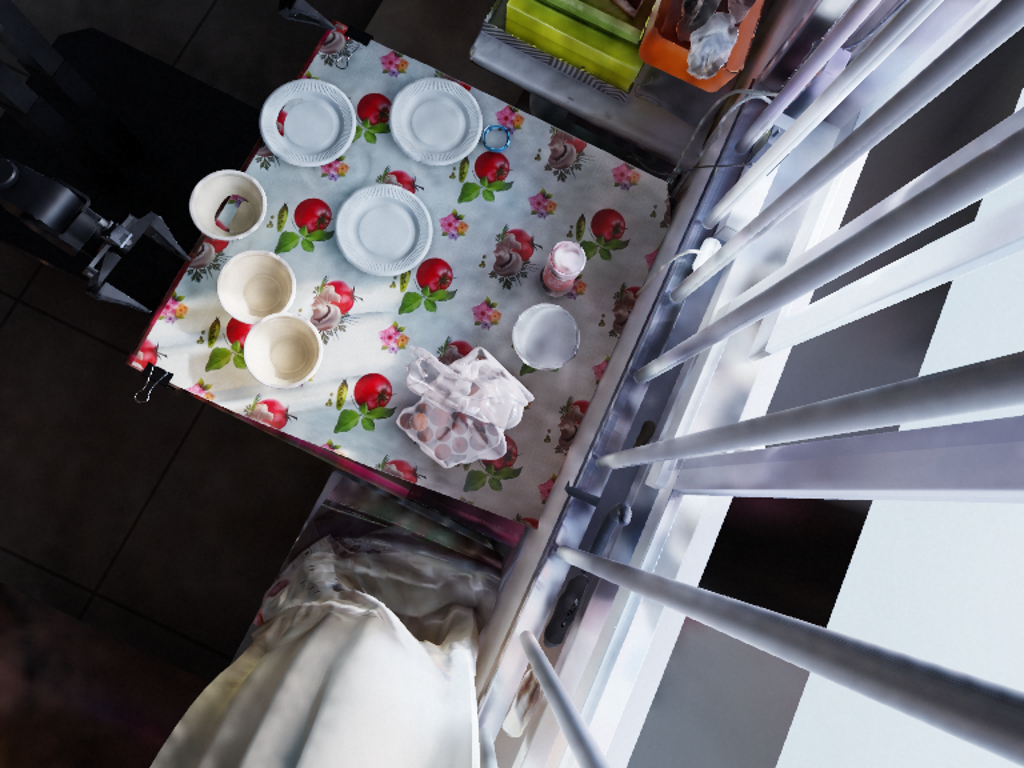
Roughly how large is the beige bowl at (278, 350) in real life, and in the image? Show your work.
Physical span ≈ 13.7 cm
Edges: (255, 378), (311, 322)
Span in the image = sqrt((311 - 255)^2 + (378 - 322)^2) = 79 px
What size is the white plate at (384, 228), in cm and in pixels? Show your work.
Physical span ≈ 18.1 cm
Edges: (335, 230), (431, 230)
Span in the image = 431 - 335 = 96 px
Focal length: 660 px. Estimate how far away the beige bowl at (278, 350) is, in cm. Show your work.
Distance = focal length * physical span / span in the image = 660 * 13.7 / 79 = 114.5 cm
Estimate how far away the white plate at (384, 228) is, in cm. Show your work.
Distance = focal length * physical span / span in the image = 660 * 18.1 / 96 = 124.4 cm
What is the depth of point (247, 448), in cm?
186.5
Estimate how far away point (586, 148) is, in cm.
131.6
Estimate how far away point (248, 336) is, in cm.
116.5
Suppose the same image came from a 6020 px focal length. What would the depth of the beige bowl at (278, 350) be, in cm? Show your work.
Distance = focal length * physical span / span in the image = 6020 * 13.7 / 79 = 1044.0 cm
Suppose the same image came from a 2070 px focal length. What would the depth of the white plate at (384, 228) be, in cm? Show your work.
Distance = focal length * physical span / span in the image = 2070 * 18.1 / 96 = 390.3 cm
